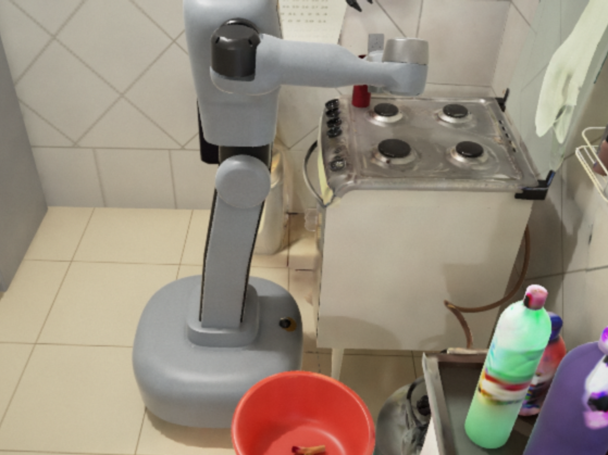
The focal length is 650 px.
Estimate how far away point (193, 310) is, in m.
2.074
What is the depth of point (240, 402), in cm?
147.6
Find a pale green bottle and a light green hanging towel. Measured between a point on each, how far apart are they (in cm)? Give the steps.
Pale green bottle: at (528, 325), depth ~ 88.8 cm
Light green hanging towel: at (596, 12), depth ~ 151.7 cm
Difference in the image plane ~ 78.5 cm
Depth difference = 151.7 - 88.8 = 62.9 cm
Total distance = sqrt(difference in the image plane**2 + depth difference**2) = sqrt(78.5**2 + 62.9**2) = 100.6 cm
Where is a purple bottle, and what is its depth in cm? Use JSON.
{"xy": [602, 389], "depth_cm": 81.6}
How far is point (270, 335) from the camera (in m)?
2.097
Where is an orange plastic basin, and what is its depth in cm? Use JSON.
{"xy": [344, 426], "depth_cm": 155.7}
